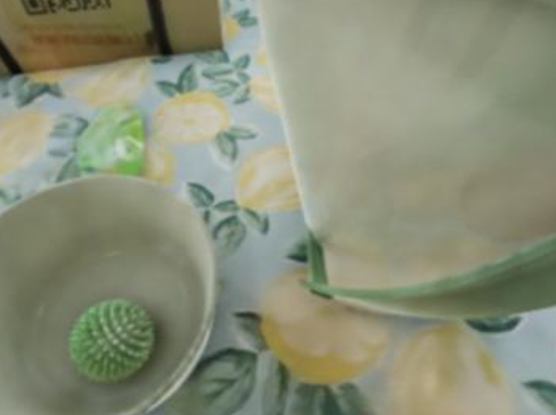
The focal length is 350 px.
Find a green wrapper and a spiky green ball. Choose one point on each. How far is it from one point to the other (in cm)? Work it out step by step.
Green wrapper: at (117, 124), depth ≈ 32.6 cm
Spiky green ball: at (123, 326), depth ≈ 19.2 cm
Gap in the image plane ≈ 15.8 cm
Depth gap = 32.6 − 19.2 = 13.4 cm
Straight-line distance = √(gap in the image plane² + depth gap²) = √(15.8² + 13.4²) = 20.7 cm
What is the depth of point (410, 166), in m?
0.10
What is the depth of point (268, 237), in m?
0.27
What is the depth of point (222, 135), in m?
0.33
